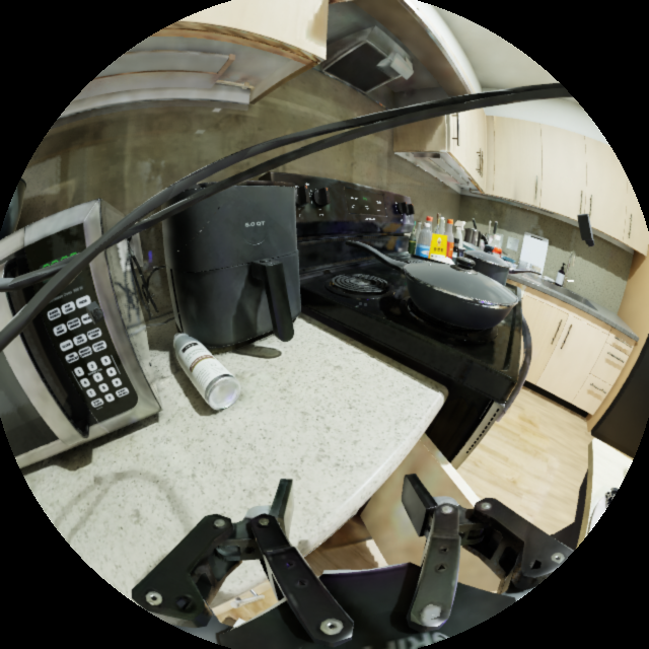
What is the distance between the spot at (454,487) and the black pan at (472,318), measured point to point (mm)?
Between the spot at (454,487) and the black pan at (472,318), the distance is 290mm.
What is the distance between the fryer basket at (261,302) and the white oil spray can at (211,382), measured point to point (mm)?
Between the fryer basket at (261,302) and the white oil spray can at (211,382), the distance is 183mm.
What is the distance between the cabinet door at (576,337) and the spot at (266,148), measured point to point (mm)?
Between the cabinet door at (576,337) and the spot at (266,148), the distance is 2053mm.
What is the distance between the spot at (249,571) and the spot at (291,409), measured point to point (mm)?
Between the spot at (249,571) and the spot at (291,409), the distance is 210mm.
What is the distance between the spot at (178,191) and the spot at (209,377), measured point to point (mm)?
Between the spot at (178,191) and the spot at (209,377), the distance is 248mm.
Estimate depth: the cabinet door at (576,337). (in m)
The z-distance from the camera to the cabinet door at (576,337) is 0.962m.
